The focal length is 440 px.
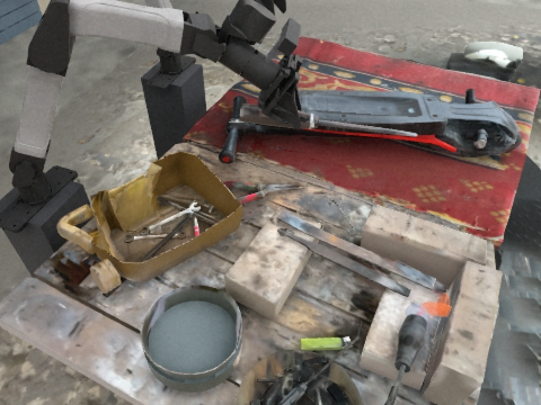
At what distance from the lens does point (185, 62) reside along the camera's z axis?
1.389 meters

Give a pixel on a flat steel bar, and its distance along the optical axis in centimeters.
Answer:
(425, 281), 74.5 centimeters

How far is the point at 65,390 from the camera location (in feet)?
4.621

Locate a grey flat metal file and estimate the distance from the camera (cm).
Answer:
[362,270], 75.5 cm

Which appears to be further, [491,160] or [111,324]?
[491,160]

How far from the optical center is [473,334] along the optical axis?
2.072 feet

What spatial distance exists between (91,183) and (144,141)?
15.35 inches

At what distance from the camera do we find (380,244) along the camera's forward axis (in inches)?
31.48

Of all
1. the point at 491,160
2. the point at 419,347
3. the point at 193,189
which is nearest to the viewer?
the point at 419,347

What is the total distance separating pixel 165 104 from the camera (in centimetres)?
136.1

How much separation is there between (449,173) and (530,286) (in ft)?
1.359

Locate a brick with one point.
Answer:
(267, 286)

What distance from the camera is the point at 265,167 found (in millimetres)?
1042

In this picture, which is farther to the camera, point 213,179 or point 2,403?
point 2,403

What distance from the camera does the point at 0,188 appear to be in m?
2.075

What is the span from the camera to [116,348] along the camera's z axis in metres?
0.701

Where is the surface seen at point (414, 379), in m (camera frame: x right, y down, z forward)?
(0.209, 0.259, 0.654)

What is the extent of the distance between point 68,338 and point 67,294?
109mm

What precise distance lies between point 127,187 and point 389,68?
91.5 centimetres

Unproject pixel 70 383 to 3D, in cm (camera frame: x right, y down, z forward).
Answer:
(-66.3, 59.9, 142.7)
